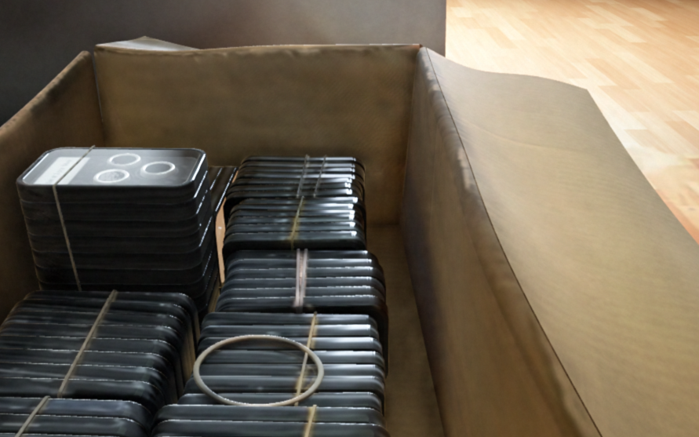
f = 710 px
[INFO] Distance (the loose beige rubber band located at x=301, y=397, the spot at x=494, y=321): 100 millimeters
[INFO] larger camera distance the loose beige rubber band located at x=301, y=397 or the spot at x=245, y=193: the spot at x=245, y=193
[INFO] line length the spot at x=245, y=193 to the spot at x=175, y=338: 140 millimeters
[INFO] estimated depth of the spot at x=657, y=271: 257 millimeters
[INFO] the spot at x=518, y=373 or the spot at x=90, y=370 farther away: the spot at x=90, y=370
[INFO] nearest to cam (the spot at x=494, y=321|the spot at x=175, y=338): the spot at x=494, y=321
